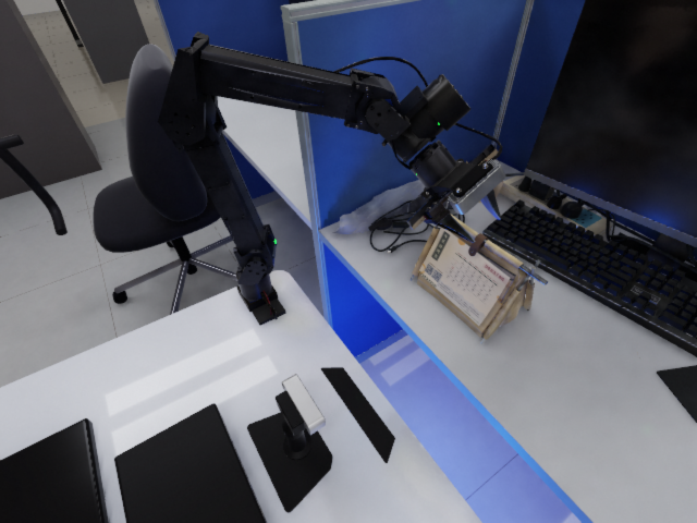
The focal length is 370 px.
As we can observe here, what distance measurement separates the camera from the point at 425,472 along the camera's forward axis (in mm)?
523

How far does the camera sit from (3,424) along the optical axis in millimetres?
572

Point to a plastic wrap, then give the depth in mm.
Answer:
[410, 193], 947 mm

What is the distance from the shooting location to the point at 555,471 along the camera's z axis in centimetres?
51.3

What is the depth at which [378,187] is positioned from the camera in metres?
0.94

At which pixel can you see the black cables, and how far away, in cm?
[384,222], 88.8 cm

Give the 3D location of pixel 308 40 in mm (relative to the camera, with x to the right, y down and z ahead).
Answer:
(-68, -378, 634)

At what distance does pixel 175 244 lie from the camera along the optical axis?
5.333 ft

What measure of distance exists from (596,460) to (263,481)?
1.537 ft

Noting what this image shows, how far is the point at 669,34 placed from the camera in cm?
53.8

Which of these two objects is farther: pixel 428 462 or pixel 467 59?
pixel 467 59

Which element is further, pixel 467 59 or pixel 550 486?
pixel 467 59

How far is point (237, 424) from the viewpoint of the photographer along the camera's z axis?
0.57m

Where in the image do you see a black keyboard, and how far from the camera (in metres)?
(640, 290), 0.691 metres

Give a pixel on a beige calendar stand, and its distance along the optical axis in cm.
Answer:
[490, 292], 63.8 cm

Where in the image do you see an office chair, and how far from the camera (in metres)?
(170, 202), 1.182 metres

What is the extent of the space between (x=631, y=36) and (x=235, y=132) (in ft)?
3.69

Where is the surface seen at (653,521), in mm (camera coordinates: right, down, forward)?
(387, 329, 469)

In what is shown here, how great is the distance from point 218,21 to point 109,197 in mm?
882

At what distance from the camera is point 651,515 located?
47.3cm

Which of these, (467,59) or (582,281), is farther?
(467,59)

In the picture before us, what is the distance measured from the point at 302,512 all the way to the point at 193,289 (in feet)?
4.86
